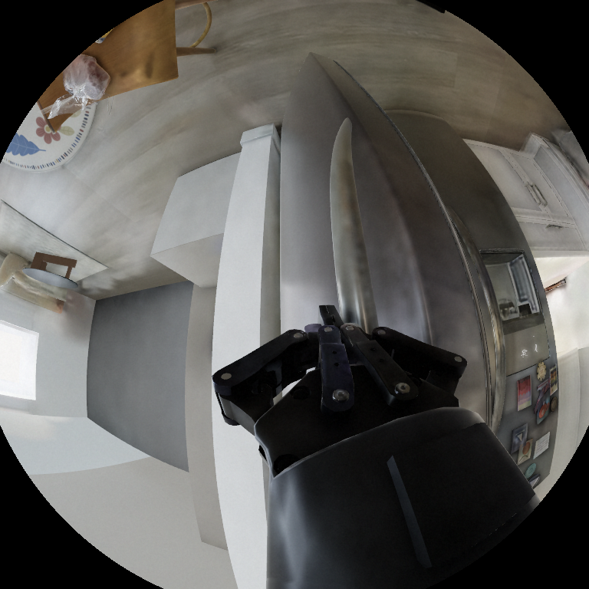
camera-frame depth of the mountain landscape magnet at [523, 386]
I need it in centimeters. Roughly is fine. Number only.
34
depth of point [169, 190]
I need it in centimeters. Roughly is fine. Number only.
137
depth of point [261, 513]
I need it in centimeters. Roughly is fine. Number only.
42
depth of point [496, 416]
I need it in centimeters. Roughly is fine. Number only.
33
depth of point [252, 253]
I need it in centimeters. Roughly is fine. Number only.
70
